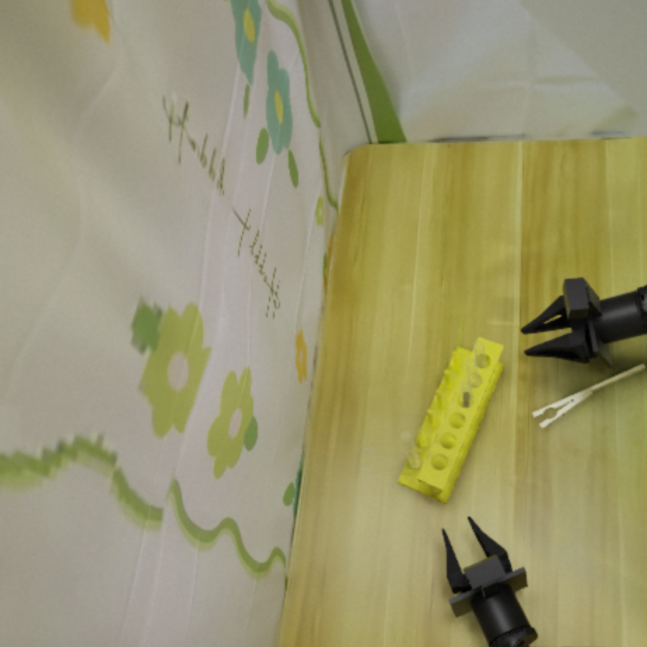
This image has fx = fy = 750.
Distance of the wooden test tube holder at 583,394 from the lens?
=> 43.6 inches
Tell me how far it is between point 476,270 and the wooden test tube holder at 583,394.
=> 10.4 inches
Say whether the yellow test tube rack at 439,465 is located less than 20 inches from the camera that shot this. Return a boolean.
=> False
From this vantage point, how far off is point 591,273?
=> 46.9 inches
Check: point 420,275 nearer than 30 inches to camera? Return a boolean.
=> False
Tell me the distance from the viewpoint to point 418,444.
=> 44.1 inches
